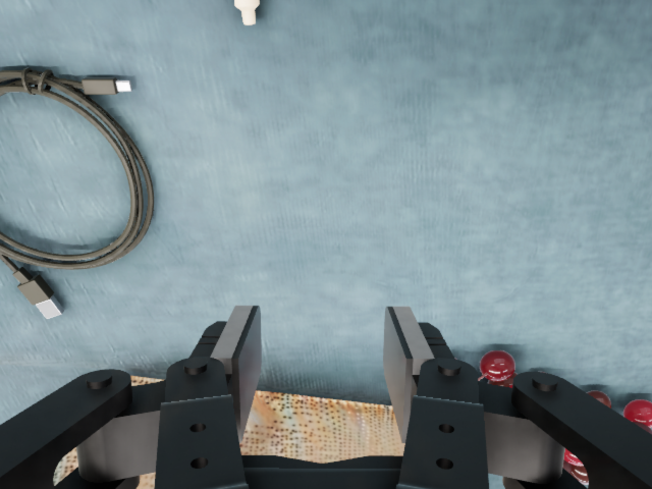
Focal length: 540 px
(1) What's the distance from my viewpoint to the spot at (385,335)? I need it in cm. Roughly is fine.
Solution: Around 16 cm.
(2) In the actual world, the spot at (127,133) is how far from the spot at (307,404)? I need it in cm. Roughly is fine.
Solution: Around 20 cm.
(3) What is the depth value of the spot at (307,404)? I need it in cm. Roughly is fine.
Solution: Around 36 cm.
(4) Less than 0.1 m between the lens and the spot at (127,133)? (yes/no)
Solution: No.
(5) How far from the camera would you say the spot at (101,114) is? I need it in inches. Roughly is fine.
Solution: Around 10 in.
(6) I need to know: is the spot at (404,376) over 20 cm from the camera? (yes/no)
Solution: No.
